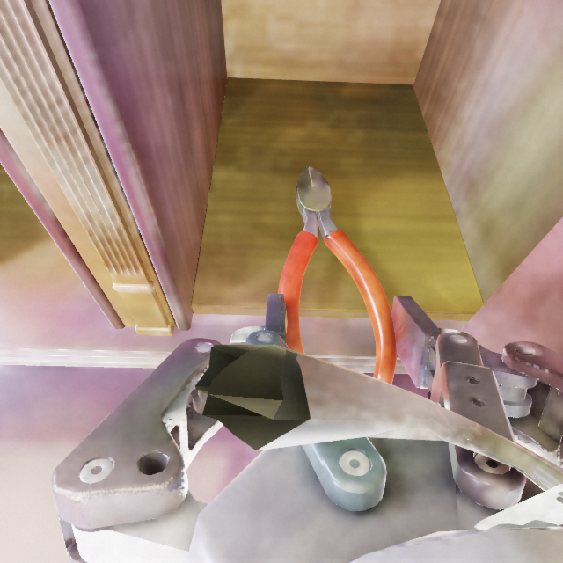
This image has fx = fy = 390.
the spot at pixel (91, 326) camera range (cm): 21.6
depth excess of the spot at pixel (41, 368) over the spot at pixel (154, 471) (cm): 12.8
camera range to the spot at pixel (478, 376) (cm): 9.8
